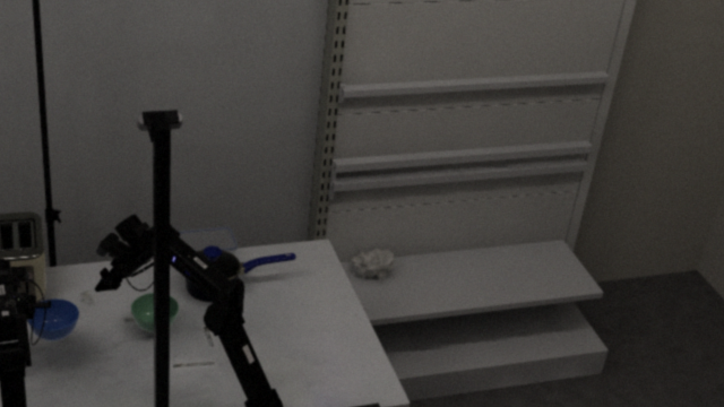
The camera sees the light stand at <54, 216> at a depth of 333 cm.
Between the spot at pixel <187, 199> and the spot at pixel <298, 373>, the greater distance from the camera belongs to the spot at pixel <187, 199>.
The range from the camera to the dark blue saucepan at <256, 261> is 317 cm.
